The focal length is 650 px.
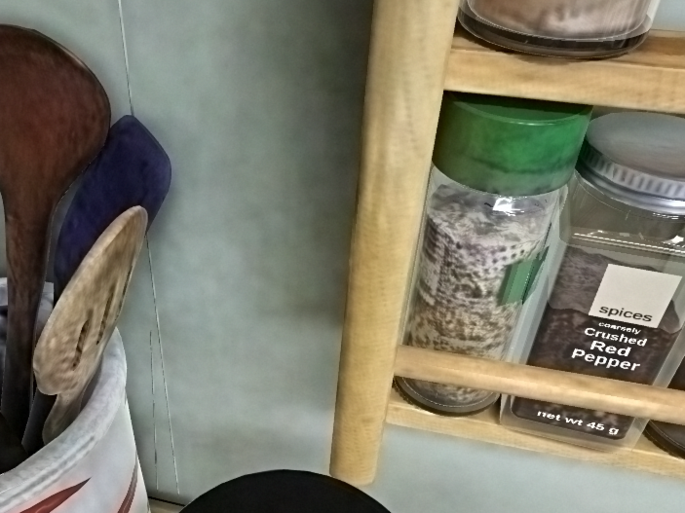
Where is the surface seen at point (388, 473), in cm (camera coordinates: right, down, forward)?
(2.6, 12.6, 37.1)

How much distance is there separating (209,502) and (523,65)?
0.125 meters

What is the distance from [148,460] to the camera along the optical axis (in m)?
0.409

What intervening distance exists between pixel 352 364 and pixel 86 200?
0.504ft

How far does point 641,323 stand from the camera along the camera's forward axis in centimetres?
19.6

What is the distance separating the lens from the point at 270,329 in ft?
1.054

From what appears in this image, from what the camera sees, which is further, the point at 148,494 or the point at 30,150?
the point at 148,494

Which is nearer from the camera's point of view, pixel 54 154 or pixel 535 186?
pixel 535 186

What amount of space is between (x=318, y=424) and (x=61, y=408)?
0.143 m

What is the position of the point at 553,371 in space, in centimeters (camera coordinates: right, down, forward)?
(6.3, 3.5, 20.0)

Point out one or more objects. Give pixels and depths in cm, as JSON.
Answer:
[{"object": "dark brown spoon", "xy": [27, 123], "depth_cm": 27.1}, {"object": "slotted wooden spoon", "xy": [89, 306], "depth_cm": 19.6}]

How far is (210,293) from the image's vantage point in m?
0.314

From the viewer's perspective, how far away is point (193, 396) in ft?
1.190

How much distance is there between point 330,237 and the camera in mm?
283

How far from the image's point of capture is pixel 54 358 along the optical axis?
7.94 inches

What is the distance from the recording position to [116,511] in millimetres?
296

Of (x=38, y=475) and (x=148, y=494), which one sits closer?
(x=38, y=475)

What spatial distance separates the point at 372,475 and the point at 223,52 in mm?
162
